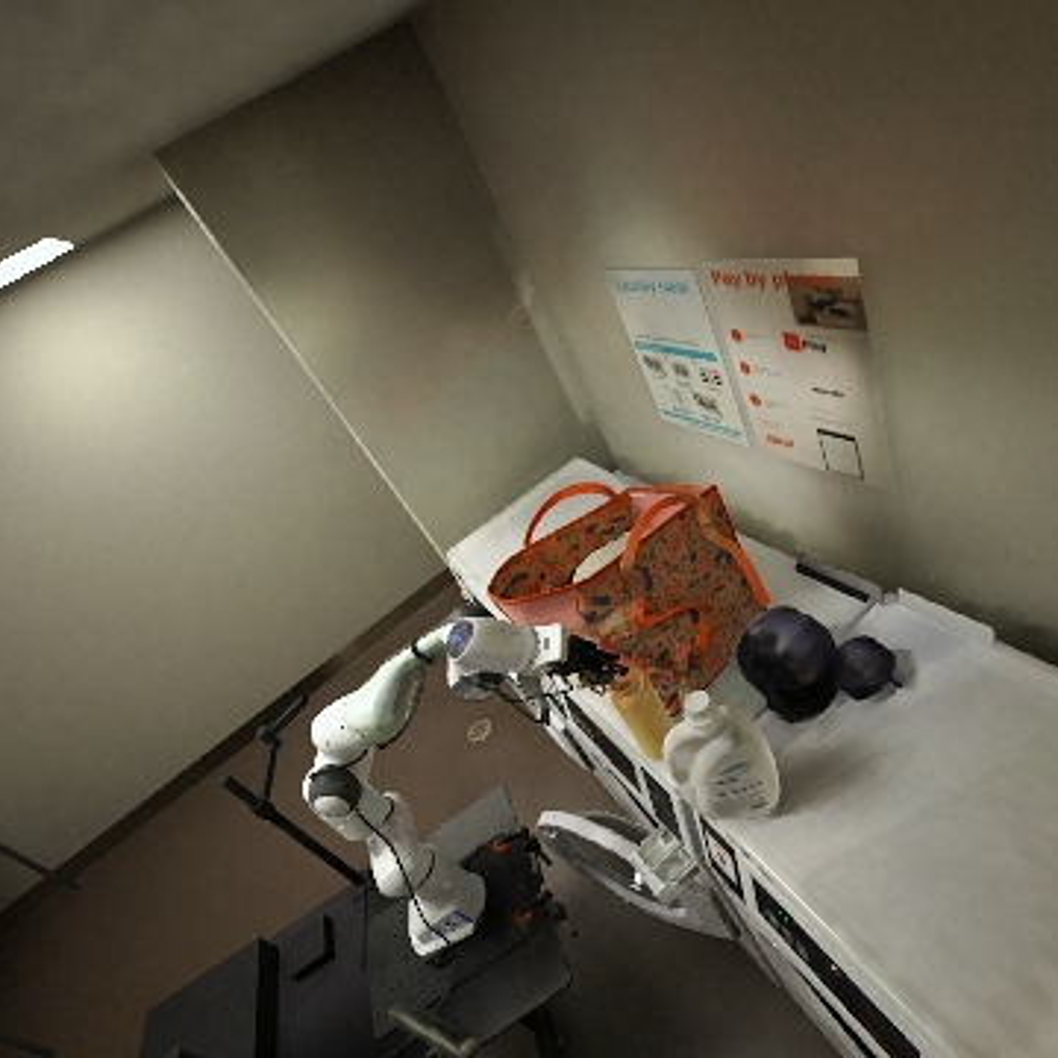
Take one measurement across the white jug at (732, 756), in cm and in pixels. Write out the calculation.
True size ~ 19.2 cm
Opposite edges: (676, 785), (766, 740)
Size in the image = sqrt((766 - 676)**2 + (785 - 740)**2) = 101 px
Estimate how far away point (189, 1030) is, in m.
1.709
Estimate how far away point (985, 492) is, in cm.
130.2
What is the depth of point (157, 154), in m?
1.742
